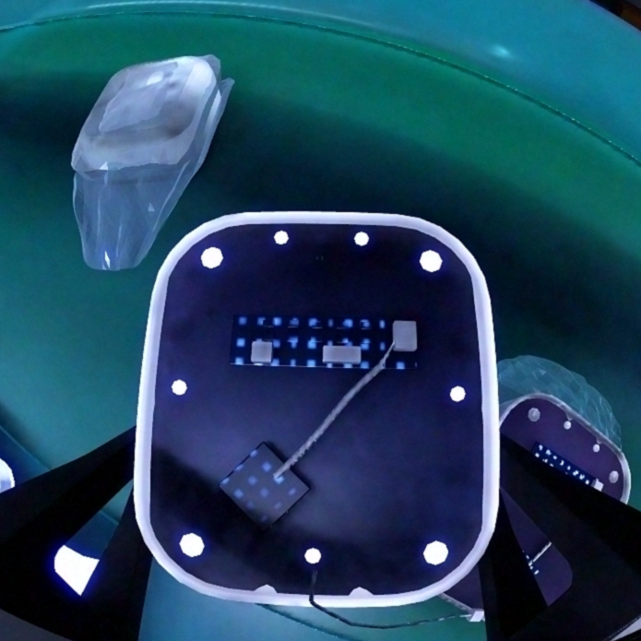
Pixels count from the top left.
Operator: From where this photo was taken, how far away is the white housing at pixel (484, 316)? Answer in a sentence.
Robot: The white housing at pixel (484, 316) appears at a camera distance of 0.095 m.
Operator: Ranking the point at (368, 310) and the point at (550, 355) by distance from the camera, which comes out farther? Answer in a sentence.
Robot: Of the point at (368, 310) and the point at (550, 355), the more distant from the viewpoint is the point at (550, 355).
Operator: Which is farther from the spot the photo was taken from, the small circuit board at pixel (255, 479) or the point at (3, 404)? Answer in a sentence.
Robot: Between the small circuit board at pixel (255, 479) and the point at (3, 404), the greater distance from the camera belongs to the point at (3, 404).
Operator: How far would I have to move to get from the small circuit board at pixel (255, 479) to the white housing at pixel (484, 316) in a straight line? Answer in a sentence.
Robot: Going straight from the small circuit board at pixel (255, 479) to the white housing at pixel (484, 316) covers 0.070 m.
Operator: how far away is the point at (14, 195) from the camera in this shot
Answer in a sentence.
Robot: The camera sees the point at (14, 195) at a depth of 0.240 m.
